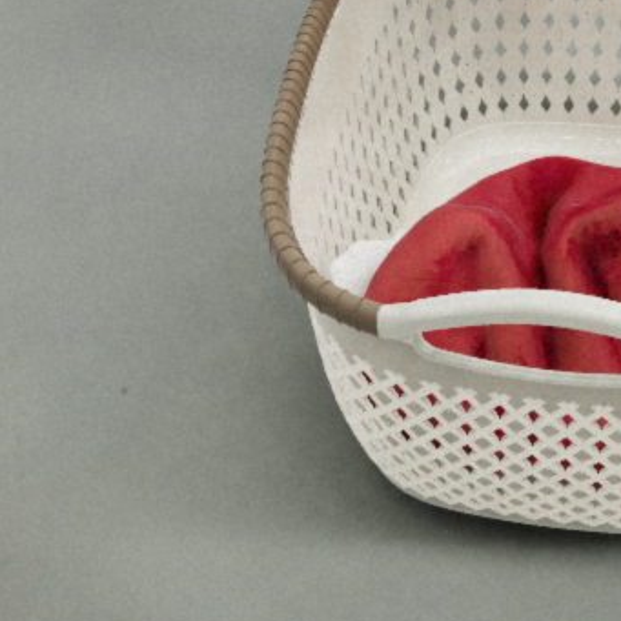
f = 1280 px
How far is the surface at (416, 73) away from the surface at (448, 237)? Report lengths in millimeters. Roughly 171 millimetres.
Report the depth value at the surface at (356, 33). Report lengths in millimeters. Approximately 564 millimetres.
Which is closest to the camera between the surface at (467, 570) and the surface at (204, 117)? Looks like the surface at (467, 570).
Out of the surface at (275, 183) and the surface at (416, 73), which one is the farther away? That would be the surface at (416, 73).
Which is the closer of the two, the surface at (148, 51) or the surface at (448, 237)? Looks like the surface at (448, 237).
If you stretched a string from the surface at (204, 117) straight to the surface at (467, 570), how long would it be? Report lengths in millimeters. It comes to 327 millimetres.
